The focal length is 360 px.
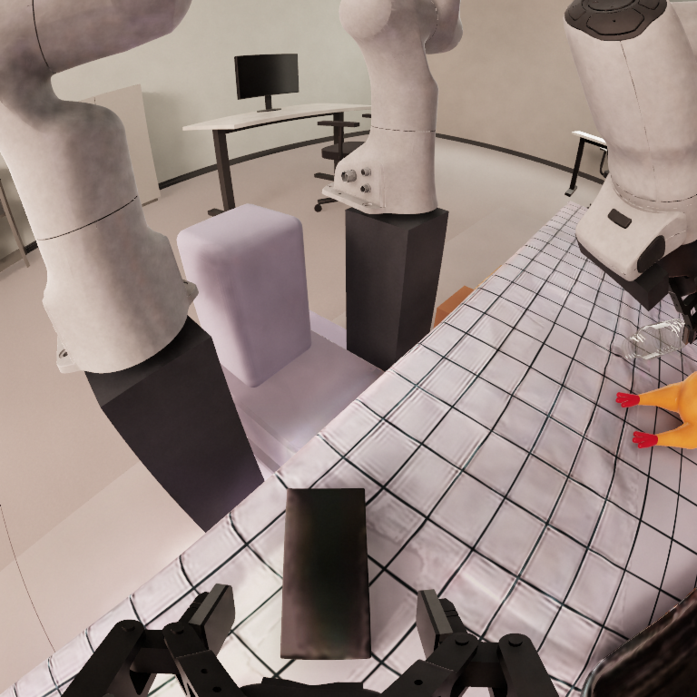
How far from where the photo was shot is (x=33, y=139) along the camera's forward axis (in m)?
0.161

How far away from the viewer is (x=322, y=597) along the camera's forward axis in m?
0.159

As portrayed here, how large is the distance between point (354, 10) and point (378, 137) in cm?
21.7

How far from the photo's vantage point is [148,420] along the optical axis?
0.345m

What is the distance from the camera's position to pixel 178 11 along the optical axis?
0.174 meters

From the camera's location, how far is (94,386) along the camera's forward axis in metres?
0.310

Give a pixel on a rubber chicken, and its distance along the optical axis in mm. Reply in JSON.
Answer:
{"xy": [682, 397], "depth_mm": 249}

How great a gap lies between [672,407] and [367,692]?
381 millimetres

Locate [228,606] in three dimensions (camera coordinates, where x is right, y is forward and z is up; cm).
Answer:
(-5.4, 12.7, -11.5)

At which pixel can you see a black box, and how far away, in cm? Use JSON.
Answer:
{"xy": [337, 528], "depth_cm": 19.0}

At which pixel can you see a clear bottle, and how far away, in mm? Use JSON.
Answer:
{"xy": [657, 342], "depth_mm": 304}

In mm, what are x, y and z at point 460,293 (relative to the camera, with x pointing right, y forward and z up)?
(367, 1139, 180)

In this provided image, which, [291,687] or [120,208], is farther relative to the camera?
[120,208]

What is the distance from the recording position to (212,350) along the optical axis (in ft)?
1.235

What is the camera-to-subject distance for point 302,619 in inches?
5.89

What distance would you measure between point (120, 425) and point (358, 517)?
0.271 metres

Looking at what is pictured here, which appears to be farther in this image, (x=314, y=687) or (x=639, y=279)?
(x=639, y=279)

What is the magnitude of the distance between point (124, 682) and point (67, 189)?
302 mm

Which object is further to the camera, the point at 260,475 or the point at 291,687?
the point at 260,475

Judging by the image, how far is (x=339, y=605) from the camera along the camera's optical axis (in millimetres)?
156
